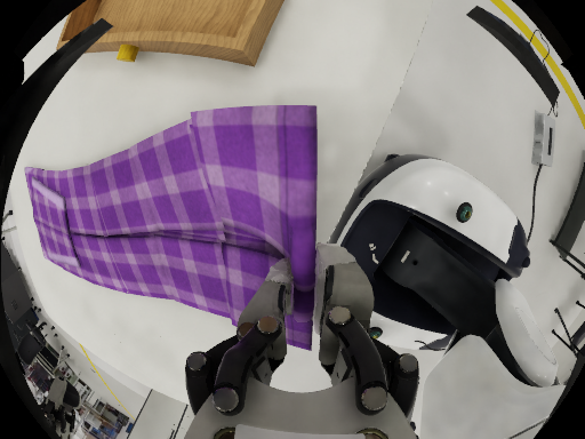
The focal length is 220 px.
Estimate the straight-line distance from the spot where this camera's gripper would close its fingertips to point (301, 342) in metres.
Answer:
0.075

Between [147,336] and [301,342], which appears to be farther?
[147,336]

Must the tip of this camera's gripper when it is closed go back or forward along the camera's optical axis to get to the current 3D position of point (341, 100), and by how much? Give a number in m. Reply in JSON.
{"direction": "forward", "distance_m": 0.019}

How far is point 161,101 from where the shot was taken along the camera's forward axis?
15.1cm

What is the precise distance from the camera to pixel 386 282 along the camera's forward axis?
2.275 feet

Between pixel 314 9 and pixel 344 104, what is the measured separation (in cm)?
8.6

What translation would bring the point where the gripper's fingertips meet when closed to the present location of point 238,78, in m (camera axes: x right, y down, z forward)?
(-0.048, -0.135, 0.015)

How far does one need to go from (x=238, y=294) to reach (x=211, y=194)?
0.084 m

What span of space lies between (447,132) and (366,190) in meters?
0.477

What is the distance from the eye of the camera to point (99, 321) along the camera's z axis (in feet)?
0.915

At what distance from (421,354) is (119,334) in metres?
1.612

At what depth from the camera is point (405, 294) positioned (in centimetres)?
66.9

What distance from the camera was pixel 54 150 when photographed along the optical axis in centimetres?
16.3

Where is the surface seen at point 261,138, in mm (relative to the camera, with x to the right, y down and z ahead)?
(-16, -40, 107)

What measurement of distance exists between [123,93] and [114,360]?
1.848 ft

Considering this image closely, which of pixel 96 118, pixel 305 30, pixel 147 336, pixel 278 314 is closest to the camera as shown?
pixel 278 314

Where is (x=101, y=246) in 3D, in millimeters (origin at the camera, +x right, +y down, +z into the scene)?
(-230, 32, 199)

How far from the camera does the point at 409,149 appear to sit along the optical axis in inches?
28.25

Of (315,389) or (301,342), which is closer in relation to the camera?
(301,342)

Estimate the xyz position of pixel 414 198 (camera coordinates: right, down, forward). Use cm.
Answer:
(27.7, -4.8, 45.9)

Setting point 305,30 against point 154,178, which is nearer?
point 305,30

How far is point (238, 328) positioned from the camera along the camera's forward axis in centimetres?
8.2

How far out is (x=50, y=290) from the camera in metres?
0.273

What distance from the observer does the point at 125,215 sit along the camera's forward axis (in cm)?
18.2

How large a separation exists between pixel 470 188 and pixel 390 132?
37.2 cm

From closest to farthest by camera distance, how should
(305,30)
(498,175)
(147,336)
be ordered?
(305,30) < (147,336) < (498,175)

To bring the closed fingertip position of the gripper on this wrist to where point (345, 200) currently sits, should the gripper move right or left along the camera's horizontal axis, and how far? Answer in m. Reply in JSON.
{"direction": "right", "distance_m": 0.037}
